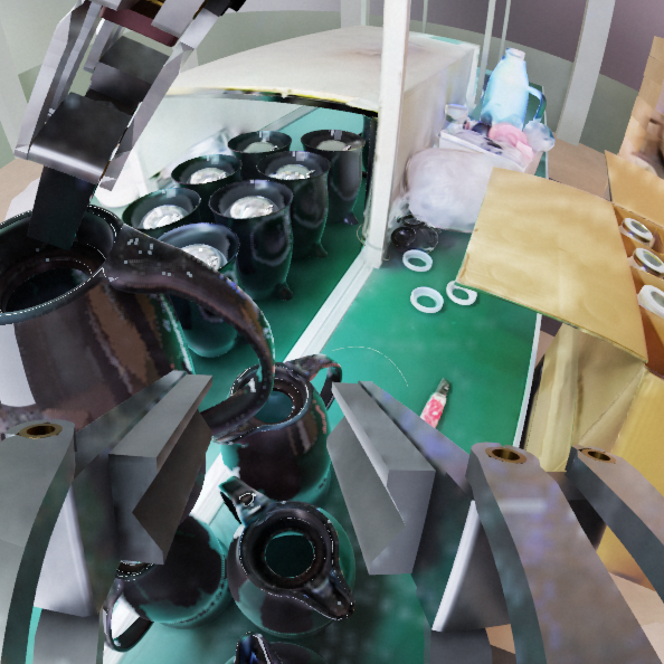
For the log: distance between the black kettle shell located at (297, 604) and the point at (243, 266) in mm? Answer in JSON. Answer: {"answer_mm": 511}
Report the depth value at the point at (94, 438). (Unit: mm) Answer in JSON. Answer: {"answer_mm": 56}
How much further from the camera does the black kettle shell located at (297, 604) appear to be than the point at (107, 178) in mm? Answer in JSON. Answer: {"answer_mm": 160}
Estimate depth: the point at (243, 266). (Unit: mm) Answer in JSON. Answer: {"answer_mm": 655}
How far away does the point at (652, 399) sit from the point where this was shot in mm? Answer in JSON. Answer: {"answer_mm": 340}
distance from camera to the point at (482, 155) in mm? Answer in JSON. Answer: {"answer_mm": 907}
